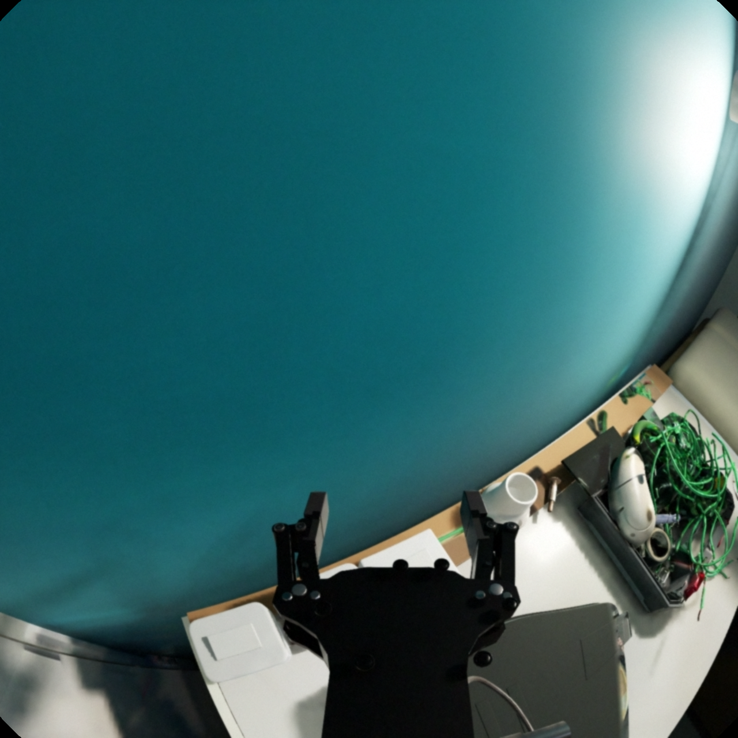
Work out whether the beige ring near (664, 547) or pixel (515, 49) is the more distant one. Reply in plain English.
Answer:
Ranking the beige ring near (664, 547) and pixel (515, 49) by depth, the farther comes out as the beige ring near (664, 547).
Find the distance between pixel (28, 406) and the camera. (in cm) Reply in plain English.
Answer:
Pixel (28, 406) is at a depth of 9.4 centimetres.
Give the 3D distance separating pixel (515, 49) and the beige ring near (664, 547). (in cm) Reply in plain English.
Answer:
A string stretched from pixel (515, 49) to the beige ring near (664, 547) would measure 52.8 centimetres.
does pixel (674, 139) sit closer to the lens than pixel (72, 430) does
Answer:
no
